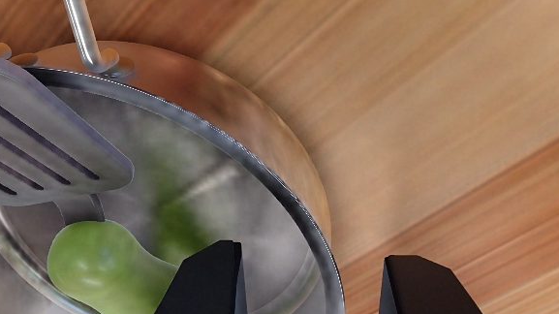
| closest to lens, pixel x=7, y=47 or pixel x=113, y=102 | pixel x=7, y=47 |
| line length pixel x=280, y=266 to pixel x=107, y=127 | 53 mm |
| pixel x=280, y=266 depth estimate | 132 mm |
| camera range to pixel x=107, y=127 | 119 mm |
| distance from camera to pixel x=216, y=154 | 118 mm |
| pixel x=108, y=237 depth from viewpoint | 104 mm |
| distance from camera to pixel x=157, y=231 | 133 mm |
